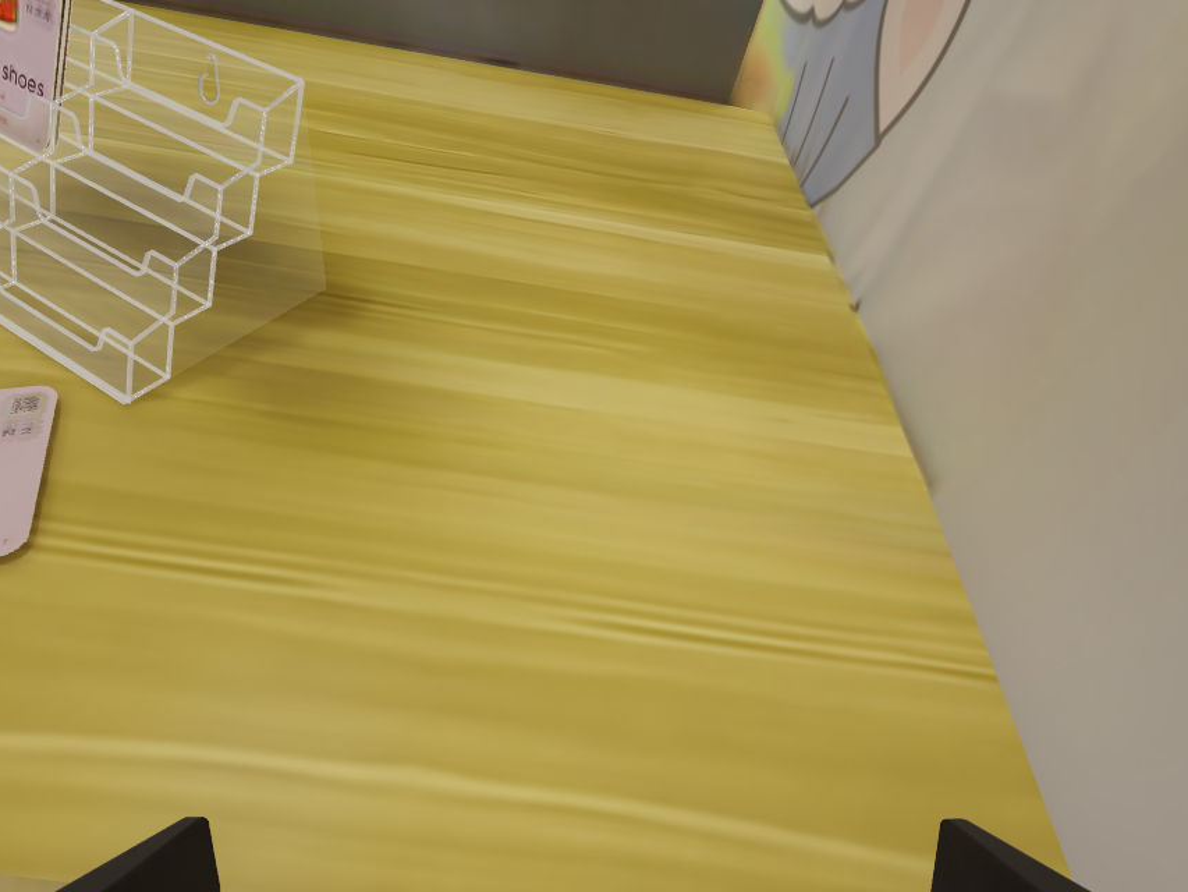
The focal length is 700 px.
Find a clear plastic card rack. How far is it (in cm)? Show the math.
Pixel: (198, 248)
Edge pixels: (8, 330), (200, 36)
Apparent size = √((200 - 8)² + (330 - 36)²) = 351 px
Physical size ≈ 14.3 cm
Depth = focal length · physical size / apparent size = 700 · 14.3 / 351 = 28.5 cm
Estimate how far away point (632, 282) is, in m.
0.374
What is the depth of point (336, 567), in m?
0.229
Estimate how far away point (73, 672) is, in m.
0.195
